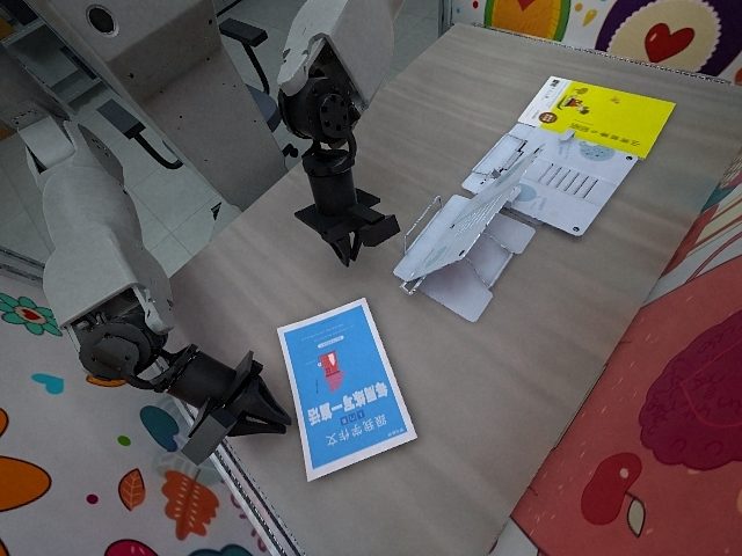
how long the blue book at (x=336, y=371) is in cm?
~22.2 cm
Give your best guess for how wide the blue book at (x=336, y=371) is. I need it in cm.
~15.6 cm
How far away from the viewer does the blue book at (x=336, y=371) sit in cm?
~46.0 cm
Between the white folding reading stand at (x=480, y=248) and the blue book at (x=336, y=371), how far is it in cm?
~32.2 cm
